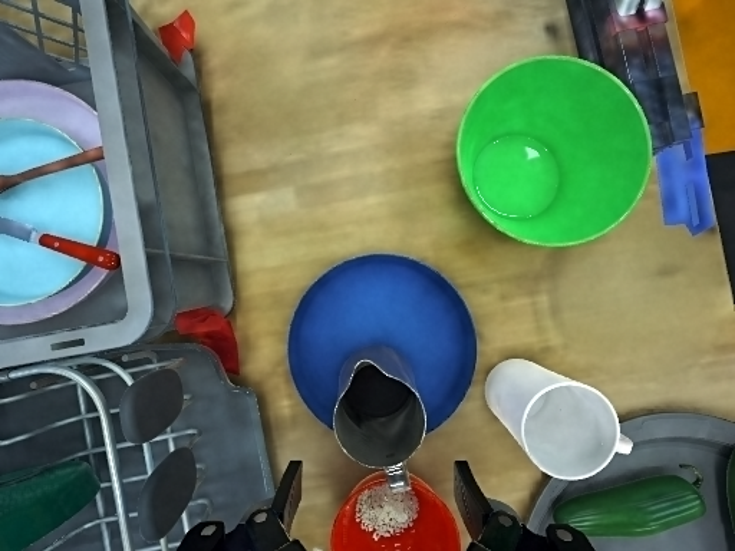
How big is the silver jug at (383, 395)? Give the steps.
Actual size ≈ 9.6 cm
Edge pixels: (373, 467), (390, 348)
Apparent size = √((390 - 373)² + (467 - 348)²) = 120 px
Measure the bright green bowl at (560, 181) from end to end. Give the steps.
Actual size ≈ 15.5 cm
Edge pixels: (456, 151), (651, 151)
Apparent size = 651 - 456 = 195 px
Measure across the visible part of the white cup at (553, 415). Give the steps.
Actual size ≈ 6.9 cm
Edge pixels: (519, 443), (590, 387)
Apparent size = √((590 - 519)² + (443 - 387)²) = 90 px
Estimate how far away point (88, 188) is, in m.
0.30
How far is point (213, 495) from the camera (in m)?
0.28
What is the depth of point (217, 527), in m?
0.11
